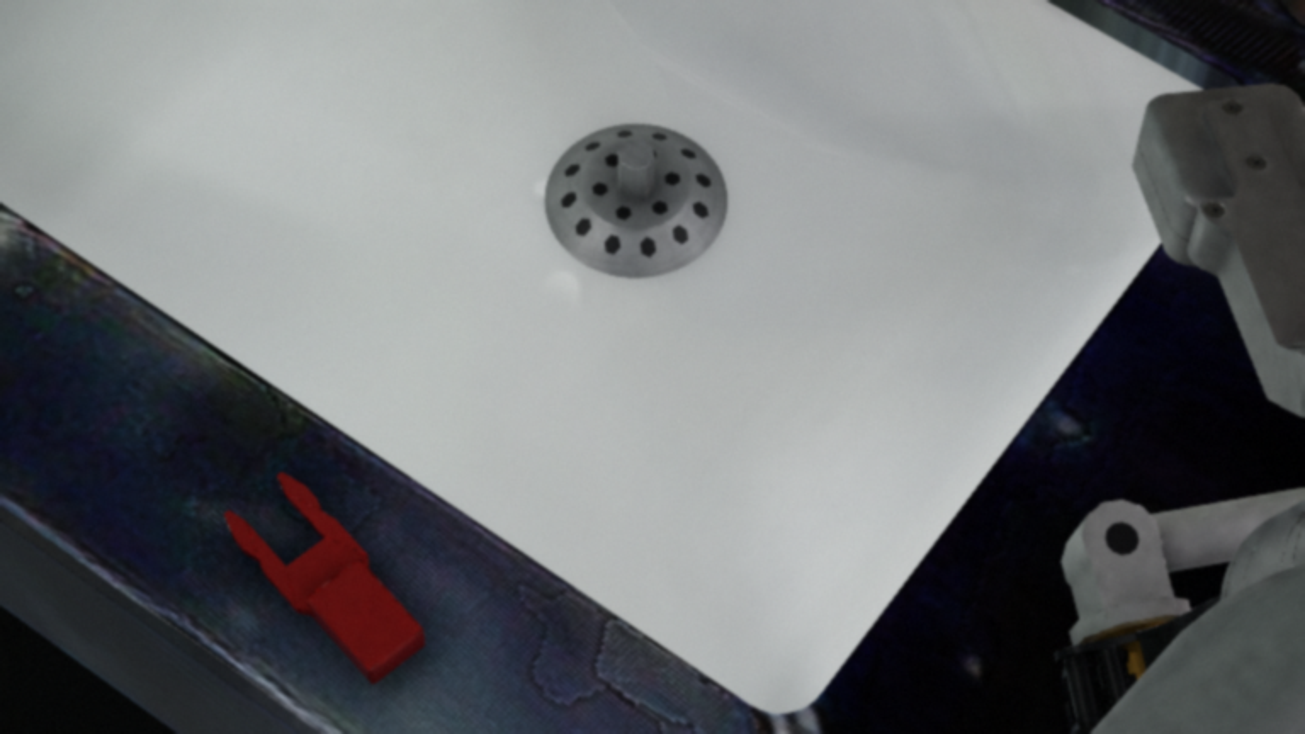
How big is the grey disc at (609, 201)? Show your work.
Real size ≈ 7.5 cm
Opposite edges: (543, 201), (726, 201)
Size in pixels = 726 - 543 = 183 px
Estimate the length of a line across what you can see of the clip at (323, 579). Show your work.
Real size ≈ 3.0 cm
Opposite edges: (292, 607), (361, 547)
Size in pixels = √((361 - 292)² + (607 - 547)²) = 91 px
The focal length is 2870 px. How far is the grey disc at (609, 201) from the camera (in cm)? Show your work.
Depth = focal length × real size / size in pixels = 2870 × 7.5 / 183 = 117.6 cm
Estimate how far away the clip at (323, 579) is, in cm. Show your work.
Depth = focal length × real size / size in pixels = 2870 × 3.0 / 91 = 94.6 cm
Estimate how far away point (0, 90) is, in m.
1.110
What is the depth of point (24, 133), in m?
1.120
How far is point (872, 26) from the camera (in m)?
1.132
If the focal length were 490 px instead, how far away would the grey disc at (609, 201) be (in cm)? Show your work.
Depth = focal length × real size / size in pixels = 490 × 7.5 / 183 = 20.1 cm
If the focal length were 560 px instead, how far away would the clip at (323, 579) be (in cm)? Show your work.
Depth = focal length × real size / size in pixels = 560 × 3.0 / 91 = 18.5 cm
